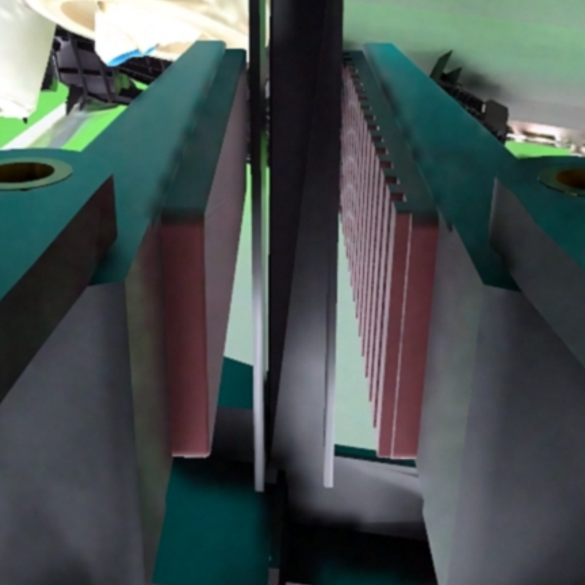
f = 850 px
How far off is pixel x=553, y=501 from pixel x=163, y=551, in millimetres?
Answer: 91 millimetres
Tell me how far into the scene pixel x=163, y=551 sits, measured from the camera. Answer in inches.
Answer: 5.2 inches
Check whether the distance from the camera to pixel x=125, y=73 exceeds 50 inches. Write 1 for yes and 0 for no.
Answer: 0
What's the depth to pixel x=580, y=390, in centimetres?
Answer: 4.8 centimetres
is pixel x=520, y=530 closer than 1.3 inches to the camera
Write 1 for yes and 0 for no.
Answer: 0
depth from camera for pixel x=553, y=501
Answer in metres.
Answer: 0.052 metres
